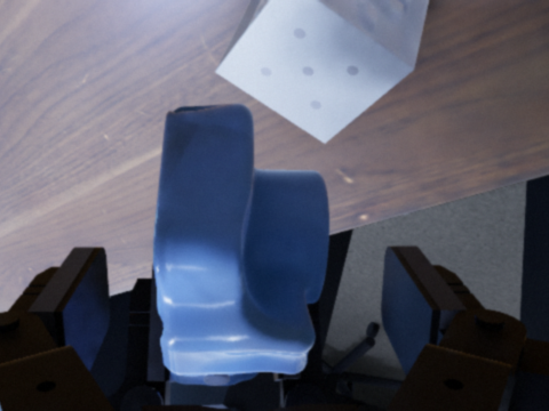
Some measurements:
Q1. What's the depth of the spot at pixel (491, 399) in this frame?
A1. 80 millimetres.

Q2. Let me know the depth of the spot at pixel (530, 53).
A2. 255 millimetres.

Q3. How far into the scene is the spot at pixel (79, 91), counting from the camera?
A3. 349 millimetres.

